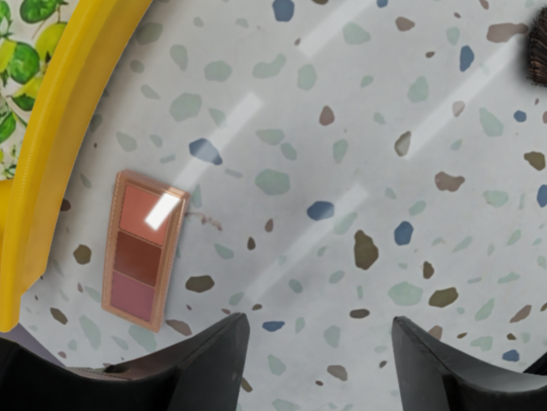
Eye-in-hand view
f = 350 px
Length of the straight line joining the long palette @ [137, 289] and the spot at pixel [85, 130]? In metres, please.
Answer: About 0.105 m
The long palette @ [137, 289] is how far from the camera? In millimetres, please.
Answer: About 217 mm
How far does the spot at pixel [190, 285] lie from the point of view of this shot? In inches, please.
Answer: About 8.8 in
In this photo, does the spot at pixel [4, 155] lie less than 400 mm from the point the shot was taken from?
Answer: Yes
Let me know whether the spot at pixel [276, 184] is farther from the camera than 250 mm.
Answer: No
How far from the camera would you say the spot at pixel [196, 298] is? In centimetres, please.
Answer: About 22.7 cm
